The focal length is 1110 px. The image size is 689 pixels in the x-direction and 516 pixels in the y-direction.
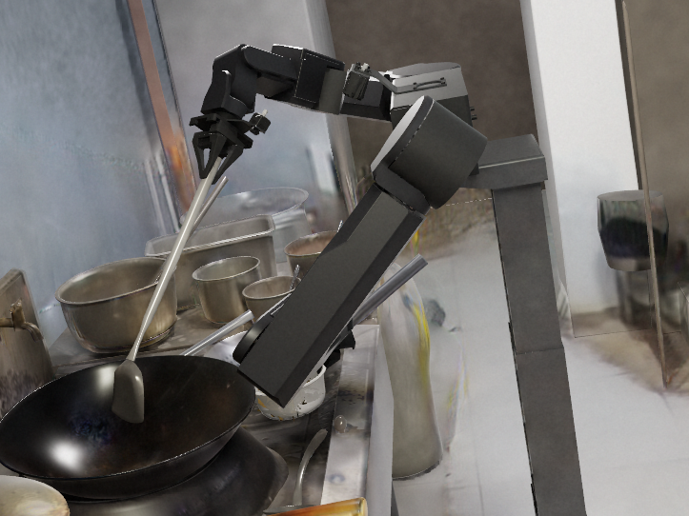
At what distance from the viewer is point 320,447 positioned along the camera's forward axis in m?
1.947

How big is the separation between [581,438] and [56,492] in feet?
7.580

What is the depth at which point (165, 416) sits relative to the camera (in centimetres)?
196.4

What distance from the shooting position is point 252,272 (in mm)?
2513

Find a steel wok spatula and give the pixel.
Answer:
[130, 375]

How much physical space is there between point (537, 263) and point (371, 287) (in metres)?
0.314

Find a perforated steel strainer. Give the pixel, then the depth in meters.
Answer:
(396,277), 2.273 meters

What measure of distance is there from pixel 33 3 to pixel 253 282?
3.570 feet

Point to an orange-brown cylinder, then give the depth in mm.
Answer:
(353,511), 1576 mm

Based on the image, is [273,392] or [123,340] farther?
[123,340]

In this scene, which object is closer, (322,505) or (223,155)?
(322,505)

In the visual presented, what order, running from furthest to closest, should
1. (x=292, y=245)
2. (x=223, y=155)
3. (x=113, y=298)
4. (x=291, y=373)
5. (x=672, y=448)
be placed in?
1. (x=672, y=448)
2. (x=292, y=245)
3. (x=113, y=298)
4. (x=223, y=155)
5. (x=291, y=373)

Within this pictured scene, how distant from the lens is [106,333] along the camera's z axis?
2.415 metres

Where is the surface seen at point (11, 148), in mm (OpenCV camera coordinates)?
(-817, -270, 2687)

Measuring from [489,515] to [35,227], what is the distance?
4.683ft

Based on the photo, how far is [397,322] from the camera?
3.124 m

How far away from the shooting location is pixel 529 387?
1.759m

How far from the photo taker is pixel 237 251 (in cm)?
266.2

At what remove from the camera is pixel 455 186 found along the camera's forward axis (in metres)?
1.468

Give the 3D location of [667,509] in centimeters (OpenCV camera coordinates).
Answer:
(83.5, 65.2, 289.2)
